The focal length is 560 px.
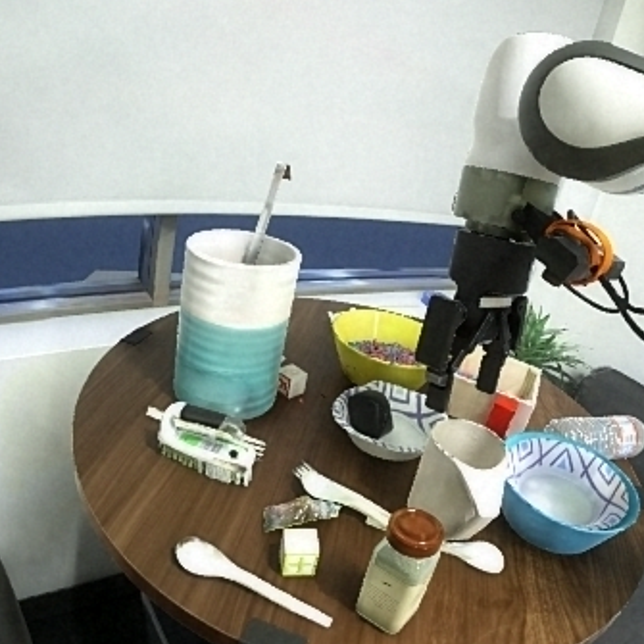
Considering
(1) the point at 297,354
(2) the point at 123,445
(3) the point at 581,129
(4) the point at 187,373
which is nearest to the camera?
(3) the point at 581,129

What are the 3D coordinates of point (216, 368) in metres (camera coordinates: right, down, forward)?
(-0.118, 0.049, 0.622)

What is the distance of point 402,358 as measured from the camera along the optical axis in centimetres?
82.9

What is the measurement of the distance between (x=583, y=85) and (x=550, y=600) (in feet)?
1.504

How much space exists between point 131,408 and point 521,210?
0.479 meters

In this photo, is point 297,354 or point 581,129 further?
point 297,354

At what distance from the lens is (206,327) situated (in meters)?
0.606

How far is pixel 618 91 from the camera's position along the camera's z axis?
0.294 meters

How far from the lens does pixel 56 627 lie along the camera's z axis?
131.5 centimetres

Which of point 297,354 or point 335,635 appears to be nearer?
point 335,635

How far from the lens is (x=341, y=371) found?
819mm

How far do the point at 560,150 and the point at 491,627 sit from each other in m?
0.399

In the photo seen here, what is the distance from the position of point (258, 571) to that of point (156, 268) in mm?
961

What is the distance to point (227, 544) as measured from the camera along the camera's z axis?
0.482m

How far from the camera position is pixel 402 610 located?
1.309 feet

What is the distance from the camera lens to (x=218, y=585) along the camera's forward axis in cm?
43.8

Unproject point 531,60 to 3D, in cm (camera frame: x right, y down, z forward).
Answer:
(16.1, -22.0, 40.8)
